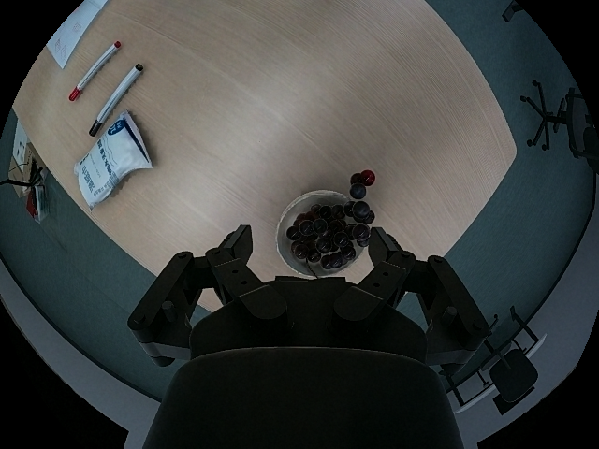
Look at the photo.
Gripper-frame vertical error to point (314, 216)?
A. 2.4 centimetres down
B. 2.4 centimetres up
A
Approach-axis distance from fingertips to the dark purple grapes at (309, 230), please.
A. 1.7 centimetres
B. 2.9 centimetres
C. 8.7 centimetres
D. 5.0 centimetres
C
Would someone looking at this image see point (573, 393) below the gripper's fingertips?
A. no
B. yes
B
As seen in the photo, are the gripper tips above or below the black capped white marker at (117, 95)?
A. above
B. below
B
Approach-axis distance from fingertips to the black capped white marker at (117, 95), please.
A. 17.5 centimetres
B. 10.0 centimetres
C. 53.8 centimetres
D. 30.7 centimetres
B
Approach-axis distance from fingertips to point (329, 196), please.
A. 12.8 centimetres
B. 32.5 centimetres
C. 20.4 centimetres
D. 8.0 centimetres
A
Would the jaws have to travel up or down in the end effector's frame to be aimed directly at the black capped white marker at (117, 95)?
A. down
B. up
B
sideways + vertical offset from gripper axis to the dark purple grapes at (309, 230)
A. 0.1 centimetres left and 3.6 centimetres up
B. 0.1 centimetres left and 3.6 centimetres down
B
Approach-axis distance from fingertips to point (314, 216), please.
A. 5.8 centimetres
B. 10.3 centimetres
B
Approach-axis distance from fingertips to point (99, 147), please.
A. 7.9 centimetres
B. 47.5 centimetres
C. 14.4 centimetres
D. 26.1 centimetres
A
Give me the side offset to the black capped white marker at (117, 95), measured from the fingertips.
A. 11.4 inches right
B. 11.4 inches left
B
